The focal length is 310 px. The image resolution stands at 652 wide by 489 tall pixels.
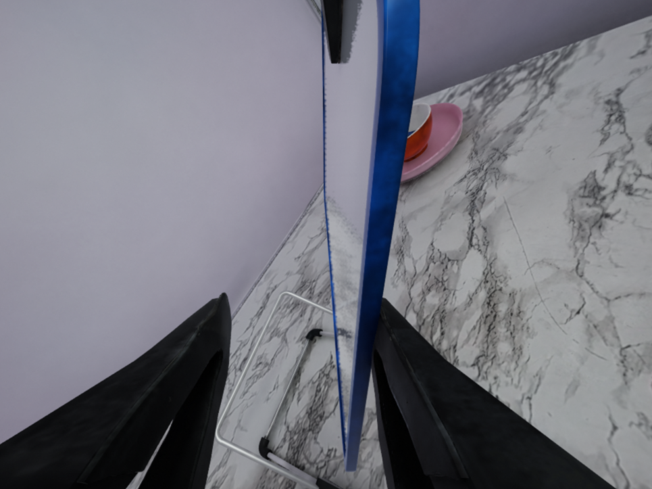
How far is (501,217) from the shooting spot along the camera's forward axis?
1.244ft

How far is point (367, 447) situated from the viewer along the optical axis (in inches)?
12.04

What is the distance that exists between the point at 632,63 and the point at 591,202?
23.6 centimetres

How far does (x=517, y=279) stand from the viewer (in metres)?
0.321

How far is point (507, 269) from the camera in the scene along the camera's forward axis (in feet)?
1.095

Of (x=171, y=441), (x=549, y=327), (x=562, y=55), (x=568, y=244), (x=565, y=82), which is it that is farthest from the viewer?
(x=562, y=55)

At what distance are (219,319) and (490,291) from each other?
317mm

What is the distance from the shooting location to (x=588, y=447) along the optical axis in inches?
8.61

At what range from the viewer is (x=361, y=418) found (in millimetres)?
119

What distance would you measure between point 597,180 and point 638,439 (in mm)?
246

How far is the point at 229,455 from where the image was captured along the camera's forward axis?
40.2 centimetres

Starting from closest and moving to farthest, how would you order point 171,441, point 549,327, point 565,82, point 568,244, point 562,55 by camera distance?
point 171,441
point 549,327
point 568,244
point 565,82
point 562,55

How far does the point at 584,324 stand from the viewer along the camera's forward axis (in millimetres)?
264

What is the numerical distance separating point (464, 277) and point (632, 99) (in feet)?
0.939

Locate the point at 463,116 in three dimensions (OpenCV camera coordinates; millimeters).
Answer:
(245, -228, 564)

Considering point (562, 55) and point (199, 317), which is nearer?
point (199, 317)

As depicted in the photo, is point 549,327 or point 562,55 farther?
point 562,55

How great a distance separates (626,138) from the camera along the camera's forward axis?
1.132ft

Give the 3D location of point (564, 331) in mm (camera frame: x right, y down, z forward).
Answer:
(200, 73, 269)

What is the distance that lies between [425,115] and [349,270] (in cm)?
52.8

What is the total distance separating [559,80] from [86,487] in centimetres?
63.1

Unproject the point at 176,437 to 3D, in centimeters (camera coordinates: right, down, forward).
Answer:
(-3.7, 4.7, 7.6)

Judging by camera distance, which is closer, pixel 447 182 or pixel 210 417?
pixel 210 417
